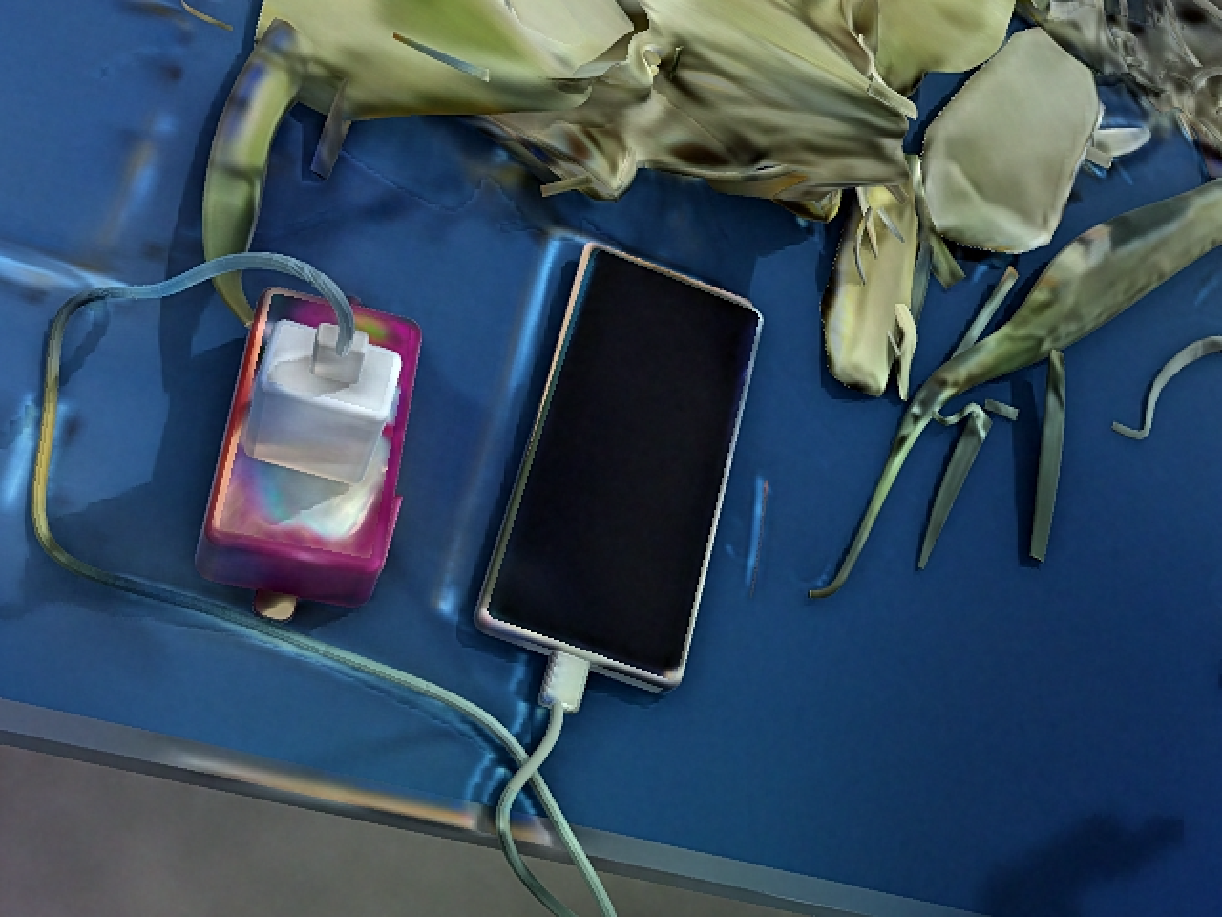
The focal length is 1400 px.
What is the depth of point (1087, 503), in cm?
60.5
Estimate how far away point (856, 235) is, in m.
0.601
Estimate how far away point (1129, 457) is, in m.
0.623
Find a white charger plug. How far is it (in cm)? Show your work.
Position in the image: (340, 407)
Opposite edges: (256, 381), (388, 416)
Size in pixels = sqrt((388 - 256)^2 + (416 - 381)^2) = 137 px
Physical size ≈ 4.0 cm
Distance from the camera = focal length * physical size / size in pixels = 1400 * 4.0 / 137 = 40.9 cm
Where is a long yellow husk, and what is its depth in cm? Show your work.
Position in the image: (856, 314)
Opposite edges: (832, 268), (910, 291)
Size in pixels = sqrt((910 - 832)^2 + (291 - 268)^2) = 81 px
Physical size ≈ 3.5 cm
Distance from the camera = focal length * physical size / size in pixels = 1400 * 3.5 / 81 = 60.5 cm
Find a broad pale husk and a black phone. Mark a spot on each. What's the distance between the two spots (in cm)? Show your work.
Broad pale husk: pixel (1043, 102), depth ≈ 66.1 cm
Black phone: pixel (560, 579), depth ≈ 50.3 cm
Gap in the image plane ≈ 30.6 cm
Depth gap = 66.1 - 50.3 = 15.8 cm
Total distance = sqrt(gap in the image plane^2 + depth gap^2) = sqrt(30.6^2 + 15.8^2) = 34.4 cm
